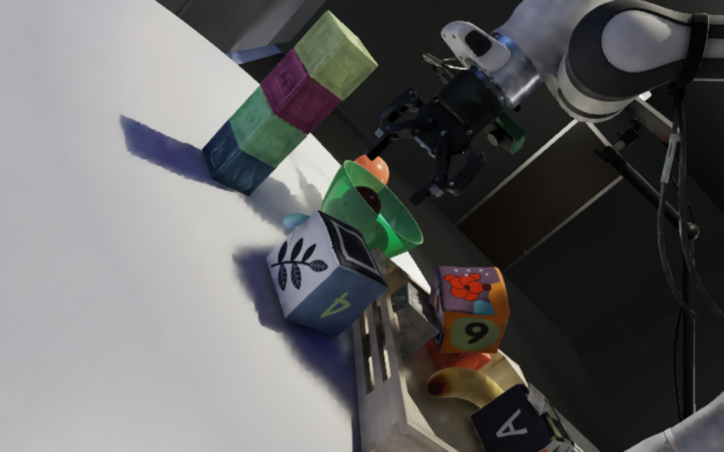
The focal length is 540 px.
From this vantage point, how far off is the yellow banana at (449, 379), in inches? The depth is 23.9 in.
From this vantage point, how far off is the blue block at (249, 176), in inches? The depth is 23.9 in.
From this vantage point, how far off is the point at (65, 272), in inches? The depth is 13.7 in.
From this vantage point, how far off is the purple block at (295, 81), in inches? The depth is 21.8 in.
From this vantage point, how far off is the green block at (271, 150), in inches? The depth is 23.4 in.
From this vantage point, how far off is the yellow-green block at (327, 50), in inches? The depth is 21.3 in.
is the point at (121, 250) behind the point at (652, 6) depth-wise no
